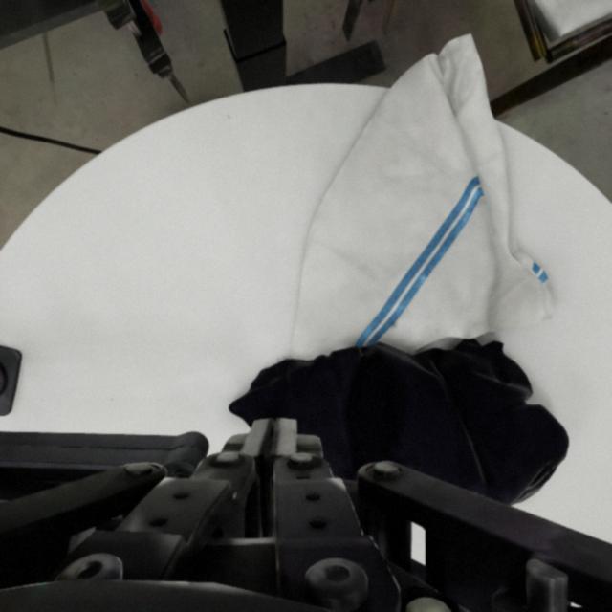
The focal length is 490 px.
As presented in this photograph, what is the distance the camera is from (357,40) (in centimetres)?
115.7

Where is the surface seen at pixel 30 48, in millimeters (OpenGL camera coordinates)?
(-636, 594, -1122)

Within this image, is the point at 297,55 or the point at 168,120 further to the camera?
the point at 297,55

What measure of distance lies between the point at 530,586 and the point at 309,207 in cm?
47.6

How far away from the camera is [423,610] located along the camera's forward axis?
2.40 inches

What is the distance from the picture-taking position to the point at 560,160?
0.53 metres

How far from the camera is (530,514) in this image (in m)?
0.08

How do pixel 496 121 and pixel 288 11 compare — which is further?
pixel 288 11

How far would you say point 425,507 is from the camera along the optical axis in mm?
86

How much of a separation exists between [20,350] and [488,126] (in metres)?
0.55

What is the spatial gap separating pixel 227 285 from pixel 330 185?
155mm

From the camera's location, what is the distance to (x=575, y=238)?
0.54m

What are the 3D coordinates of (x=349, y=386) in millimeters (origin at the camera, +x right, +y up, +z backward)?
(42, -78, -469)

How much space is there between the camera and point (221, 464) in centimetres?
10.5

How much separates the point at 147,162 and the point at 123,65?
0.80 m

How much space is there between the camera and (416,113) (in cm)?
49.7

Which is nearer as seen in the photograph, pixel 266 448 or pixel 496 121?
pixel 266 448
